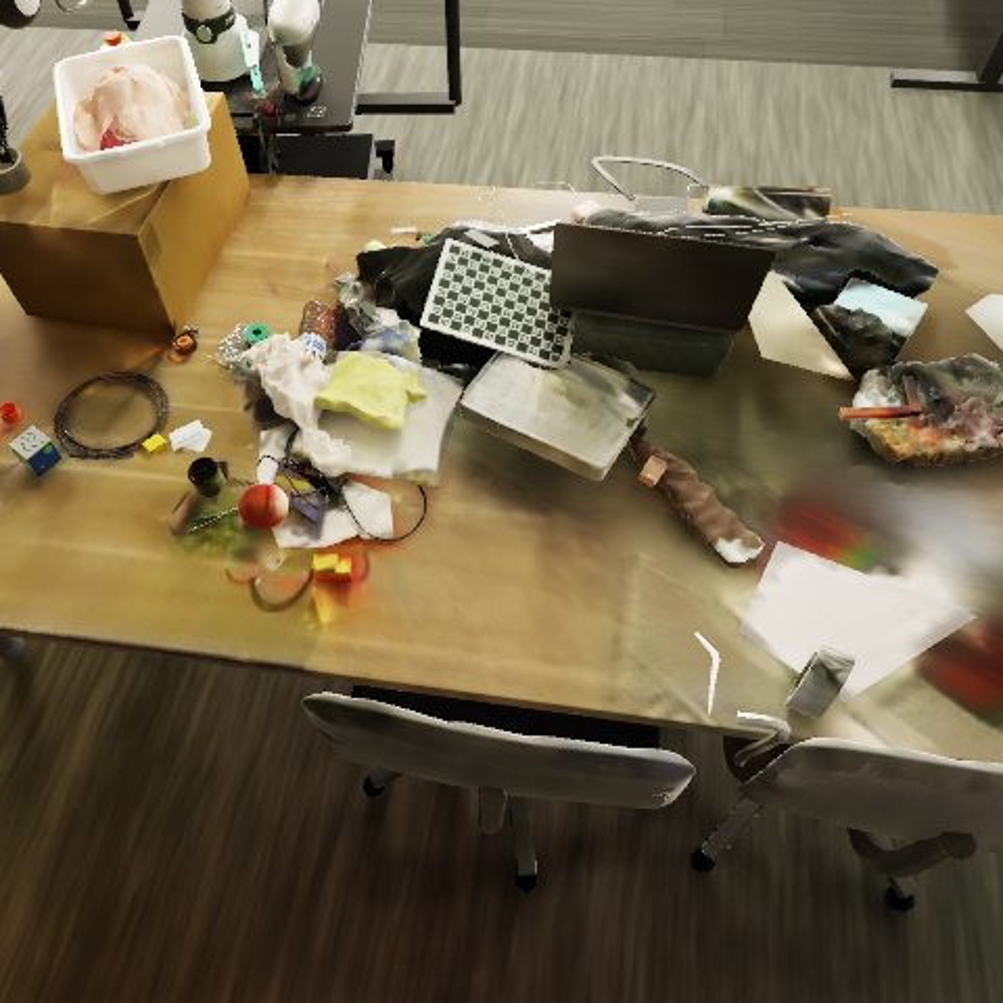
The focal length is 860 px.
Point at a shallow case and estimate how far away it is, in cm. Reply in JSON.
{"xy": [544, 423], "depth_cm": 147.7}
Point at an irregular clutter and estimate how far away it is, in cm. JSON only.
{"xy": [974, 393], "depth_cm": 149.3}
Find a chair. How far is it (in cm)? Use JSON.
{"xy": [999, 818], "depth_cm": 103.6}
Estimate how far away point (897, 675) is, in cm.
128.0
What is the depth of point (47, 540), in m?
1.512
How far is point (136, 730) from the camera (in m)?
2.040
